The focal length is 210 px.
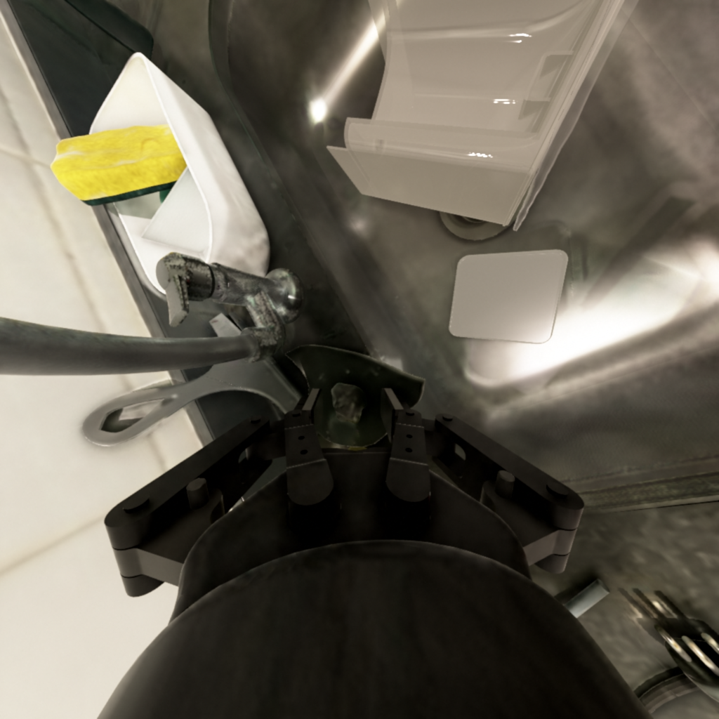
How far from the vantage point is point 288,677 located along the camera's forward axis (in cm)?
1.7

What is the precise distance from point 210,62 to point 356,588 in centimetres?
38.9

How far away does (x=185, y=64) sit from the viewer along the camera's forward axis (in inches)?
8.58

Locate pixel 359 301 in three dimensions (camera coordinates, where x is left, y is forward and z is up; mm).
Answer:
(0, 224, 62)

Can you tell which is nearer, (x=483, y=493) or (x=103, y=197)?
(x=483, y=493)

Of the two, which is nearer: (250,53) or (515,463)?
(515,463)

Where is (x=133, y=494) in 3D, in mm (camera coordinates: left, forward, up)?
(66, 61, -39)

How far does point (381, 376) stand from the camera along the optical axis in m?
0.166

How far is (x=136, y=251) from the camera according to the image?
0.639ft

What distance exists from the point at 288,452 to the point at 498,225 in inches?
12.50

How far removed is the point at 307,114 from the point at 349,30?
9.0 centimetres

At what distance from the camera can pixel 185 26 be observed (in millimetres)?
210

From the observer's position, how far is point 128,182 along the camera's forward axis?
17.4cm

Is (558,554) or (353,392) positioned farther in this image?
(353,392)

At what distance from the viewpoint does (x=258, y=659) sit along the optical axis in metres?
0.018

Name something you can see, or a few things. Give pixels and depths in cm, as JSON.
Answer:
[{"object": "grey tap lever", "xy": [194, 281], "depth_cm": 12.7}, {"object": "grey utensil", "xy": [248, 380], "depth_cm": 20.4}, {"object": "light grey lid", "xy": [487, 311], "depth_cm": 25.5}]

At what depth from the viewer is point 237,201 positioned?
184mm

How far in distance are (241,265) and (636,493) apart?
32.7 centimetres
